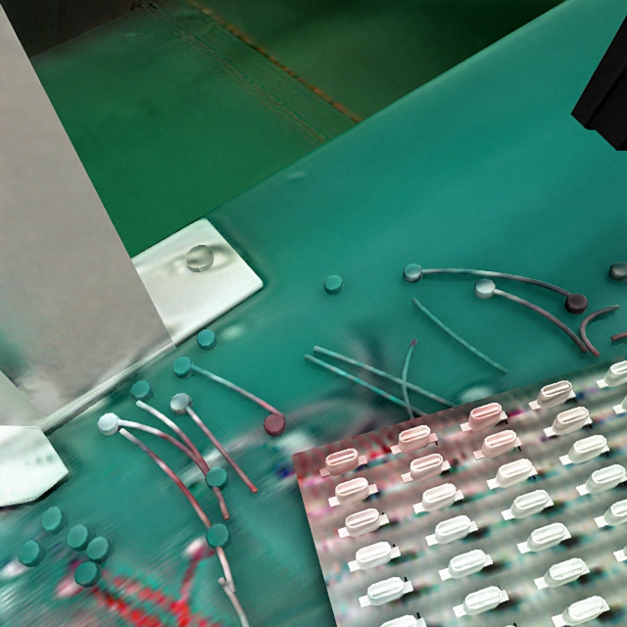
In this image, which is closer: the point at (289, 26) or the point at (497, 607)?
The point at (497, 607)

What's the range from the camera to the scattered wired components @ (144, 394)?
Around 17.1 centimeters

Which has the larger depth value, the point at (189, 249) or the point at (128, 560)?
The point at (189, 249)

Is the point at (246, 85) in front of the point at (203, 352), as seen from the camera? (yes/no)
No

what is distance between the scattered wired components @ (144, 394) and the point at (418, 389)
Around 7.5 centimeters

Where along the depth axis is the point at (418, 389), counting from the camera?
Around 16.2 centimeters

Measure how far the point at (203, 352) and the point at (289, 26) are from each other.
Around 49.0 centimeters

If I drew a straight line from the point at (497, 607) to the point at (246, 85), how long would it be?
Around 49.0 centimeters

